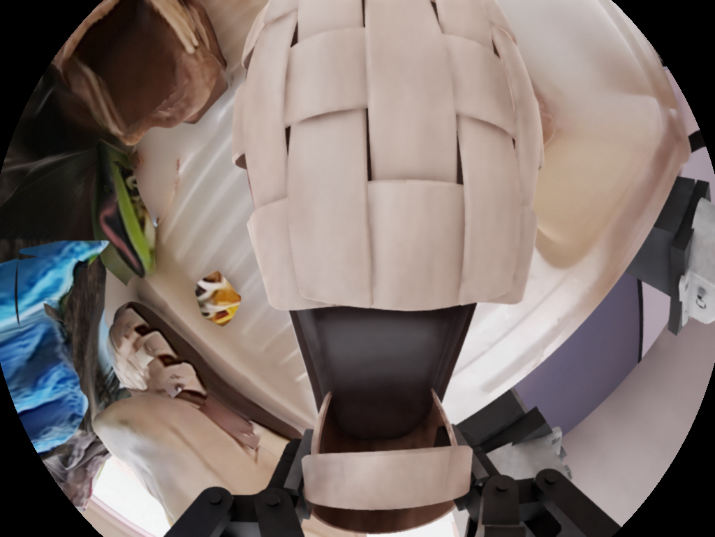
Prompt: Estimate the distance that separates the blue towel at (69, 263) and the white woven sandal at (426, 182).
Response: 13.1 cm.

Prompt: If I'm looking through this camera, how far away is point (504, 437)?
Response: 21.3 cm.

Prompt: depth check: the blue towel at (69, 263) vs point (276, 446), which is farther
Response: Point (276, 446).

